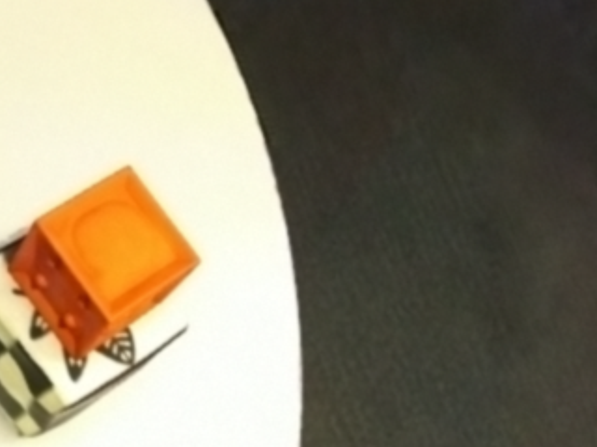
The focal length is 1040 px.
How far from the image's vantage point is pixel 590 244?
6.147 feet

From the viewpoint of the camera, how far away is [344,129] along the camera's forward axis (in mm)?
1714

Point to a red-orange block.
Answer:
(94, 269)

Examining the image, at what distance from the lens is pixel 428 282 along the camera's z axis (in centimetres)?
166.6

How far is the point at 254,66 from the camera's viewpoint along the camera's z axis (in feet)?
5.50

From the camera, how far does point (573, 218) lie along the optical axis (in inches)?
74.04

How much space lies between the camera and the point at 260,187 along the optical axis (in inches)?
25.40

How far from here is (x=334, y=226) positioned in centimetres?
162.3

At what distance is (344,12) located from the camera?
5.983ft

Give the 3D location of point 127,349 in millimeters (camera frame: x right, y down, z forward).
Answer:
(-79, 58, 471)

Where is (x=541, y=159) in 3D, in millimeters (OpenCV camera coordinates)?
(425, -109, 1905)
